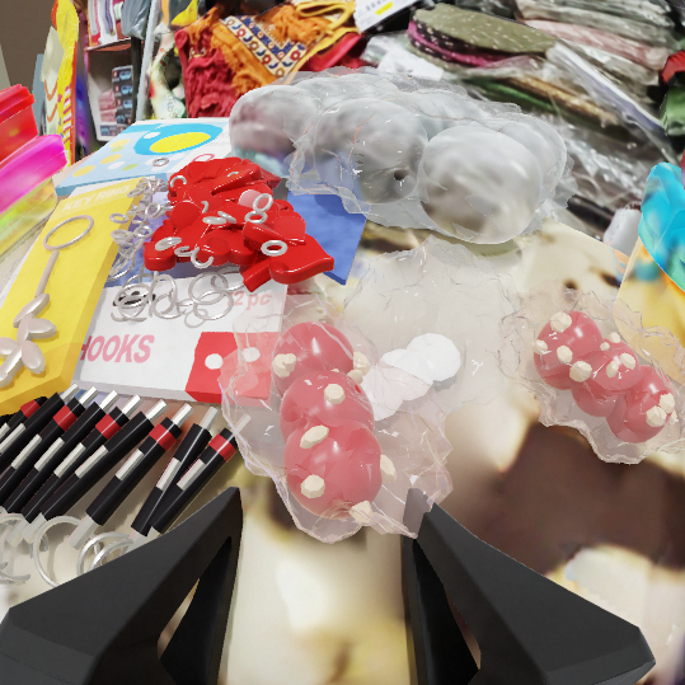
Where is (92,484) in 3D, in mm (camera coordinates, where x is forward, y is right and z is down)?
(105, -81, 45)

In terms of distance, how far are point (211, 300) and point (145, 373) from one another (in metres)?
0.042

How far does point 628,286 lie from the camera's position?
0.529 feet

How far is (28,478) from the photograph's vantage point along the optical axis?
0.323ft

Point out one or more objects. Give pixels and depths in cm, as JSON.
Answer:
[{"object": "yellow keychain card", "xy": [80, 270], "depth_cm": 15.6}, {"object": "clear plastic bag", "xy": [320, 418], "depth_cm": 9.2}]

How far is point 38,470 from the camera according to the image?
100 millimetres

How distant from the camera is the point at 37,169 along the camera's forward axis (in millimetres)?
196

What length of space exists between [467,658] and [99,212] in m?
0.255

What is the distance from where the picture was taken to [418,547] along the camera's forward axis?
0.093 meters

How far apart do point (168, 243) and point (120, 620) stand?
14.8 centimetres

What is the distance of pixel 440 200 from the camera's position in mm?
180

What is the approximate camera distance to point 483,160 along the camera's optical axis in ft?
0.523

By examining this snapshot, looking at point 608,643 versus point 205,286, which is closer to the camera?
point 608,643

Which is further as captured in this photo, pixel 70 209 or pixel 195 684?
pixel 70 209

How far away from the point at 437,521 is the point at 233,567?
0.188 ft

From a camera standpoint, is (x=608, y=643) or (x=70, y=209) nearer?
(x=608, y=643)

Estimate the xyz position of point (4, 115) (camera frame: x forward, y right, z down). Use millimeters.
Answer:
(160, -215, -151)

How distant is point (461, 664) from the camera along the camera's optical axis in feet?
0.227
